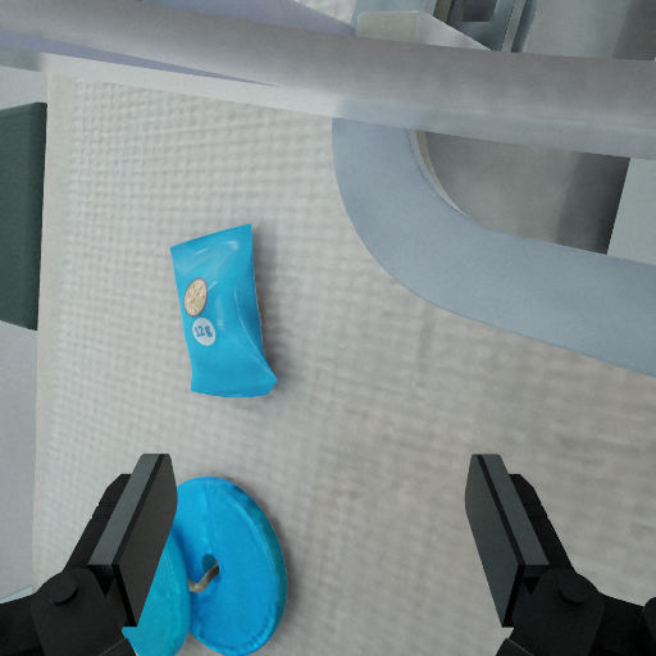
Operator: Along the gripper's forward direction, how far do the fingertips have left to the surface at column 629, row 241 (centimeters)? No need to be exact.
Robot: 6 cm
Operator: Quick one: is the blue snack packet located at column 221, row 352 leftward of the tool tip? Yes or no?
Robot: yes
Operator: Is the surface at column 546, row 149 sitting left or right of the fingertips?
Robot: right
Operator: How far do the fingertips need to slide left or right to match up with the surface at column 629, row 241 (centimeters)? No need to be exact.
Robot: right 11 cm
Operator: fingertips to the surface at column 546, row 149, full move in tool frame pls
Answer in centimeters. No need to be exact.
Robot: right 7 cm, up 8 cm, forward 4 cm
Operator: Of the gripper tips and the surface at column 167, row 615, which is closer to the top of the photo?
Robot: the gripper tips
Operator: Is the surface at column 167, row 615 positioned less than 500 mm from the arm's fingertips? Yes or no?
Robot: yes
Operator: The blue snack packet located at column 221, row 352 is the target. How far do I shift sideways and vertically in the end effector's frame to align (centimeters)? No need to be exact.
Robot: left 6 cm, down 4 cm
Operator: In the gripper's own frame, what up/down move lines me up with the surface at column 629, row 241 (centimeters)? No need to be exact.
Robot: up 5 cm
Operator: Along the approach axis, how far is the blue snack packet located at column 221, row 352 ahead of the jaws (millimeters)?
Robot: 134 mm
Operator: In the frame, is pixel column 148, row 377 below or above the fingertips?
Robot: above
